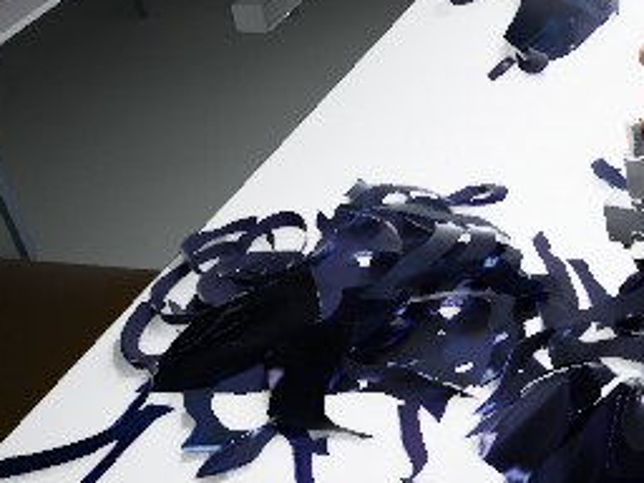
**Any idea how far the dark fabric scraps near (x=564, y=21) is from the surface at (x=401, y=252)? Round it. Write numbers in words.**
one hundred four centimetres

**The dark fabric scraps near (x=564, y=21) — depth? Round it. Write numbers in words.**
three hundred forty-three centimetres

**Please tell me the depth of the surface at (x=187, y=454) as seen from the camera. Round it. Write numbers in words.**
two hundred thirty-five centimetres

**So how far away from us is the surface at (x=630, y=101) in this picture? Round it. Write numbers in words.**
three hundred five centimetres

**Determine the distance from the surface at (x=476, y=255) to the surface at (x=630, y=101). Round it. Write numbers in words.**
eighty-one centimetres

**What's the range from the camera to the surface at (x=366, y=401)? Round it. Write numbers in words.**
two hundred thirty-four centimetres

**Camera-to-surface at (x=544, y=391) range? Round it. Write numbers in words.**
two hundred five centimetres

